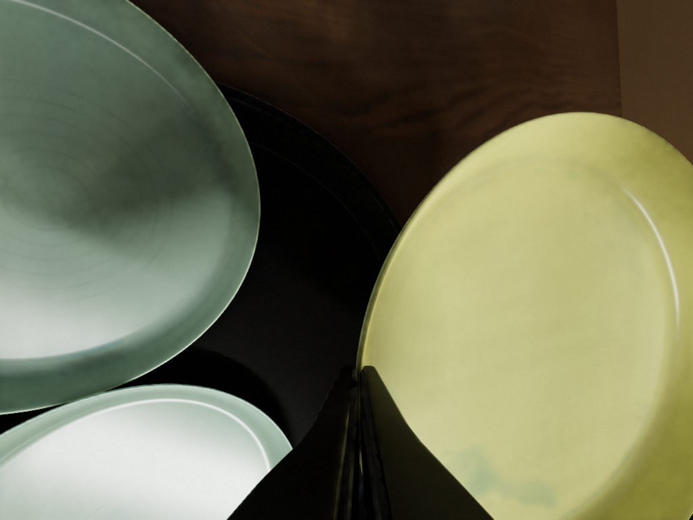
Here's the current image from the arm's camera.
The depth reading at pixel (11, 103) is 0.127 m.
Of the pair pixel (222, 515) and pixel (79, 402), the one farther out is pixel (222, 515).
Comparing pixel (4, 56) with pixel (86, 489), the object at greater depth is pixel (86, 489).
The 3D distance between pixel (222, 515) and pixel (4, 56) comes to 0.258 m.
